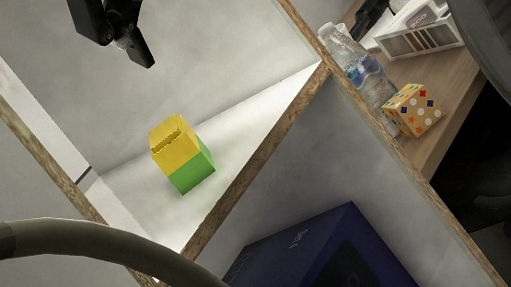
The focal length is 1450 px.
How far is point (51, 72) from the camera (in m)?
1.311
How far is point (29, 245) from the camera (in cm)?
15.8
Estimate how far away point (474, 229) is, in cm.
228.4
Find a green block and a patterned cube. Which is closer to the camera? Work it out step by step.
Green block: at (200, 161), depth ≈ 109.2 cm
Patterned cube: at (416, 115), depth ≈ 207.9 cm
Comparison: 109.2 < 207.9
Closer: green block
